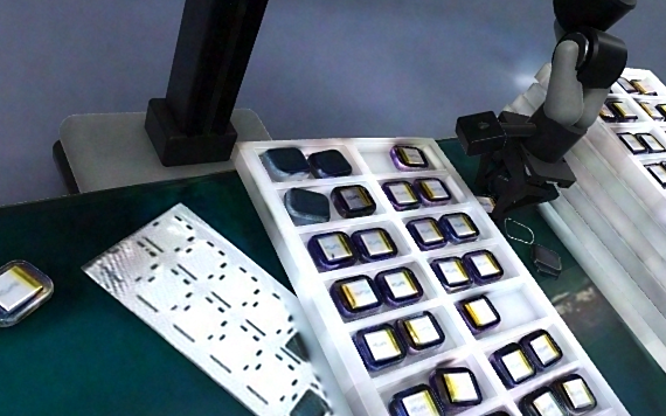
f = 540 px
[request] Kindly provide the distance between pixel (275, 367) and pixel (331, 200). Give it in mm. Digits only.
[reply] 201
[request] Kindly provide the distance between pixel (122, 389) and pixel (432, 247). Give it in mm. Digits only.
[reply] 335
[request] Kindly provide the distance between pixel (233, 2) and pixel (306, 112). Give it in mm. Digits only.
[reply] 873
[request] Please report the distance between the lens and pixel (141, 75). Give it in mm. Digits only.
[reply] 1626
[request] Give the depth of pixel (233, 2) relative to the camera. Give it in mm. Digits only.
[reply] 949
[request] Depth-wise, pixel (306, 112) or pixel (122, 389): which comes first?
[reply] pixel (122, 389)
